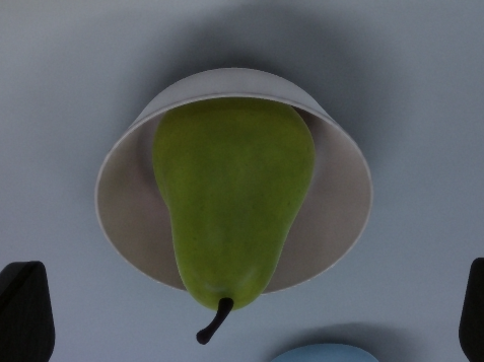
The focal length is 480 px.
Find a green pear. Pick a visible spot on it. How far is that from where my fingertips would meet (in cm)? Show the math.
Where the fingertips would meet: at (254, 266), depth: about 11.2 cm
Green pear: at (203, 162), depth: about 17.4 cm
Ahead = object depth - fingertip depth = 17.4 - 11.2 = 6.2 cm
Right of the fingertips: about -1.5 cm
Down from the fingertips: about -2.7 cm
Distance = sqrt(ahead^2 + right^2 + down^2) = sqrt(6.2^2 + (-1.5)^2 + (-2.7)^2) = 6.9 cm
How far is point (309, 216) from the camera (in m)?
0.249
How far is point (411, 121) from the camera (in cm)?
23.4
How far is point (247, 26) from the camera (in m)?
0.202
